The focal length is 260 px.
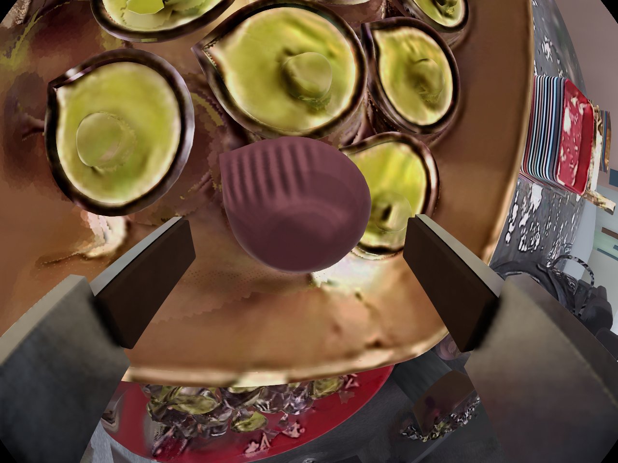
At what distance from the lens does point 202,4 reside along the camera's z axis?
6.9 centimetres

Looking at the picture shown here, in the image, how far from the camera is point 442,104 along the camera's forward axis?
12.6cm

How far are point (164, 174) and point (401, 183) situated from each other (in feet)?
0.386

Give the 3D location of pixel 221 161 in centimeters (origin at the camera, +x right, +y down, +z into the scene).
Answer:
(-3.8, -3.0, 10.4)

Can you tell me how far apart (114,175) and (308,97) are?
0.085 meters

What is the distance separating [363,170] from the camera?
0.122 meters

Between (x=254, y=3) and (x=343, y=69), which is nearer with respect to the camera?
(x=254, y=3)

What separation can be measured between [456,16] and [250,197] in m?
0.177

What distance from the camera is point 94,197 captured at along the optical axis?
8.0 centimetres

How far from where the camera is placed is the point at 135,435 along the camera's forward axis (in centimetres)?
22.0

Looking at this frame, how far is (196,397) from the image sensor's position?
0.257 meters

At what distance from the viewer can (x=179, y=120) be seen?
0.085 metres

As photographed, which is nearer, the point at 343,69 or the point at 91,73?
the point at 91,73

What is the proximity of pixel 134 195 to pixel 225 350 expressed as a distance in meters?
0.073

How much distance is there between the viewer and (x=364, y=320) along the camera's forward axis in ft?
0.433

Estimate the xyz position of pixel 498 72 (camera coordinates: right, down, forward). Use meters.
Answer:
(0.115, -0.097, 0.104)

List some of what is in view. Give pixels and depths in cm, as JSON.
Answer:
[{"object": "dark-rimmed yellow-green teardrop", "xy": [319, 65], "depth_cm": 8.6}, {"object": "red tray", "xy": [575, 179], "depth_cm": 67.2}, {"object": "purple-brown dome", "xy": [301, 191], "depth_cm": 9.1}]
